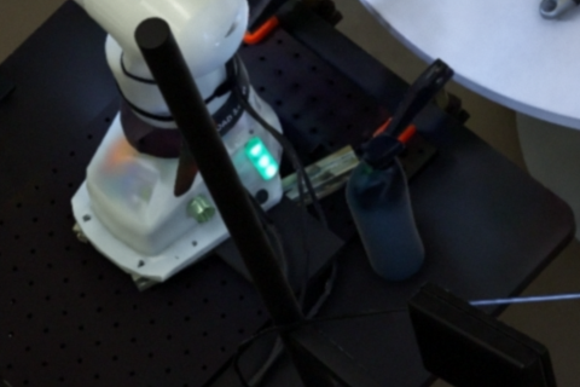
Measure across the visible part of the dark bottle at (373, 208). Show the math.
Real size: about 5.7 cm
Edges: (351, 213), (410, 202)
Size in pixels = sqrt((410 - 351)^2 + (213 - 202)^2) = 60 px
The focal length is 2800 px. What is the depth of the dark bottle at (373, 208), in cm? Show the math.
Distance from the camera = focal length * real size / size in pixels = 2800 * 5.7 / 60 = 266.0 cm
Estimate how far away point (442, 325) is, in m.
2.24
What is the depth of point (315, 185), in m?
2.74
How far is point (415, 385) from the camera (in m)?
2.66
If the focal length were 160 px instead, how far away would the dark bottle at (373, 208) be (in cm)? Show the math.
Distance from the camera = focal length * real size / size in pixels = 160 * 5.7 / 60 = 15.2 cm
